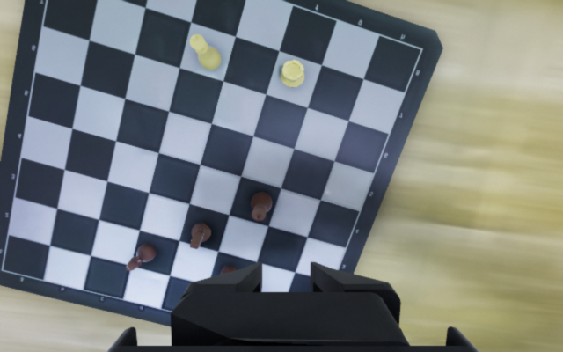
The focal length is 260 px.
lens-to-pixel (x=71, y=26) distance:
8.1 inches
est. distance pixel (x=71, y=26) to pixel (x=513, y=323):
19.8 inches
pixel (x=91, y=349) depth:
10.7 inches
